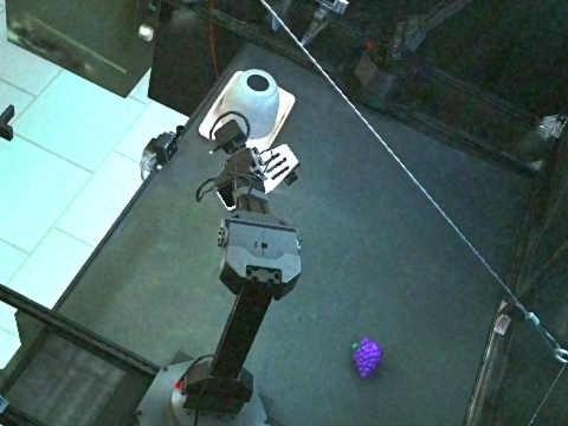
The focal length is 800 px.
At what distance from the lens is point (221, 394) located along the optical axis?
3.898 feet

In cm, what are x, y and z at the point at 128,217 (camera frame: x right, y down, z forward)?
(-29.7, 0.8, 151.8)

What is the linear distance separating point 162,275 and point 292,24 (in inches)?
31.00

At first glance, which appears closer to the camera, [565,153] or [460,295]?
[460,295]

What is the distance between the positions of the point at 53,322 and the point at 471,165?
0.98 meters

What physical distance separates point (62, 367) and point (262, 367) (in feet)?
1.12

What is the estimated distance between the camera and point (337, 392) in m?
1.41

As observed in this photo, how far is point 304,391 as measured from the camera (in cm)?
140.0

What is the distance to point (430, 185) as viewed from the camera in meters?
1.75

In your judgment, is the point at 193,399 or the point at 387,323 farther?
the point at 387,323

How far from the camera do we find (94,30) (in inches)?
98.41

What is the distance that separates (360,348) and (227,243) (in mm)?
530

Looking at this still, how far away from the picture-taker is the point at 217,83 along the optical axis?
1.77 m

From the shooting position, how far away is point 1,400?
1.24 meters

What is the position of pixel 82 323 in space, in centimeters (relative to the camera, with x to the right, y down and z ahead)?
(-34.8, 19.1, 137.3)

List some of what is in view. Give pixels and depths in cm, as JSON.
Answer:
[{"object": "purple grapes", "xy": [366, 363], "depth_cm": 142.0}]

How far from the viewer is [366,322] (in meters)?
1.51

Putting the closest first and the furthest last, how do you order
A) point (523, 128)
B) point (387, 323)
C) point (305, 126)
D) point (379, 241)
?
1. point (387, 323)
2. point (379, 241)
3. point (305, 126)
4. point (523, 128)
